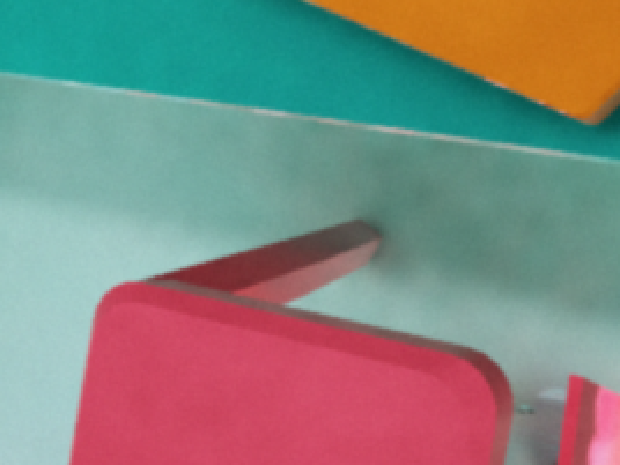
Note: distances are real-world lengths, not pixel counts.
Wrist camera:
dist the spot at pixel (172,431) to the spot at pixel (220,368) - 0.050 metres
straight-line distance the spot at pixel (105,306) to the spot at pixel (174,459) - 0.101 metres
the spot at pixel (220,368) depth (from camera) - 0.533 metres
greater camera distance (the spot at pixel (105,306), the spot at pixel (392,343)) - The spot at pixel (105,306)
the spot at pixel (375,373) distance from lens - 0.485 metres
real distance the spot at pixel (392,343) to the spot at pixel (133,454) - 0.178 metres
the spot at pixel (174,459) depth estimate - 0.549 metres
